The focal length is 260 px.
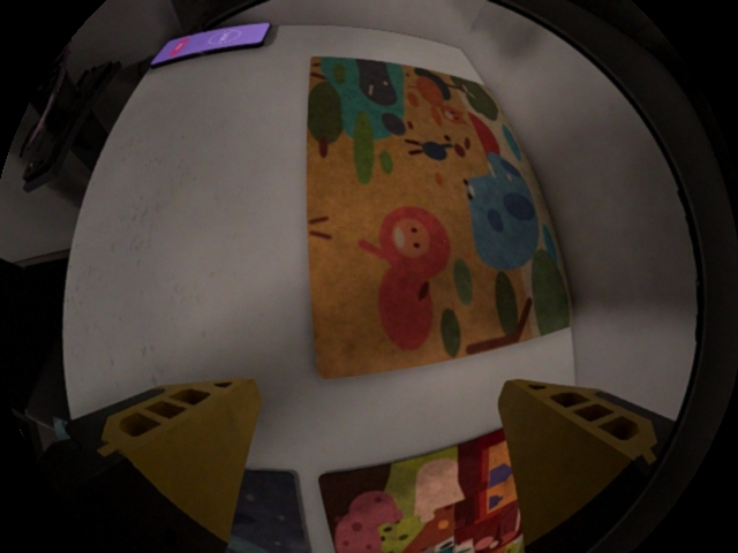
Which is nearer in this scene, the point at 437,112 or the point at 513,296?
the point at 513,296

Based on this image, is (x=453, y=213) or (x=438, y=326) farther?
(x=453, y=213)

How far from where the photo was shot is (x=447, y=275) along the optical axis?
175 millimetres

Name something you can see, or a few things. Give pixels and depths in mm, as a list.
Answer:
- phone (234, 43): 194 mm

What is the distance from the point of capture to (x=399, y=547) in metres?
0.118

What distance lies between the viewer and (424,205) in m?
0.186

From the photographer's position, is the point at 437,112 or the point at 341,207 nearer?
the point at 341,207

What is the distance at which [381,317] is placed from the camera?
0.521ft

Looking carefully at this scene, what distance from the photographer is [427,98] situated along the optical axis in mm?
223

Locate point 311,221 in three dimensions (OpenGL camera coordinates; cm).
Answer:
(-3.7, 3.5, -16.5)

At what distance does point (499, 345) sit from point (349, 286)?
0.116m

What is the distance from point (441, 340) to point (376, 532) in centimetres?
14.8

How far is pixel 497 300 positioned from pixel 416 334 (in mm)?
71

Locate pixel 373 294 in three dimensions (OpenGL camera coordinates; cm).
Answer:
(0.2, -1.1, -16.1)

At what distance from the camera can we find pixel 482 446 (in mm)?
150

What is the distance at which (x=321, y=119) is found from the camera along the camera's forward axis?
7.42 inches

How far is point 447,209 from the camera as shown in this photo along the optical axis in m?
0.189

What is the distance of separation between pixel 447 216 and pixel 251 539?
0.916 feet
